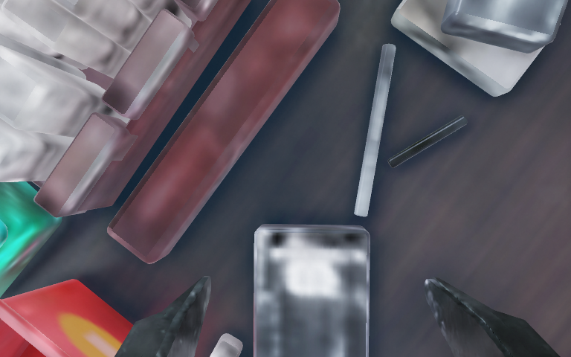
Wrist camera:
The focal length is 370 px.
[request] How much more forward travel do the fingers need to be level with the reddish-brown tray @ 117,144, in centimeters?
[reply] The reddish-brown tray @ 117,144: 3.4 centimeters.
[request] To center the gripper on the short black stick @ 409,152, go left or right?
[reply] Right!
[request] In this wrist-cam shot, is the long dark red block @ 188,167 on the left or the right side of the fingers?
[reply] The answer is left.
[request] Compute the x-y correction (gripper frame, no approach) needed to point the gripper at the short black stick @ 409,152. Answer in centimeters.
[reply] You'd move 4.8 centimeters to the right and 3.6 centimeters up.
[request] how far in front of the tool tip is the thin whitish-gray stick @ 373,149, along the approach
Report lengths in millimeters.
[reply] Roughly 55 millimeters ahead of the tips.
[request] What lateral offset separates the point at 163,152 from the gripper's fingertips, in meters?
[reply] Around 0.067 meters to the left.
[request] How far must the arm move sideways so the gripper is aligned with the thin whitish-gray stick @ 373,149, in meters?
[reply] 0.031 meters to the right, approximately.
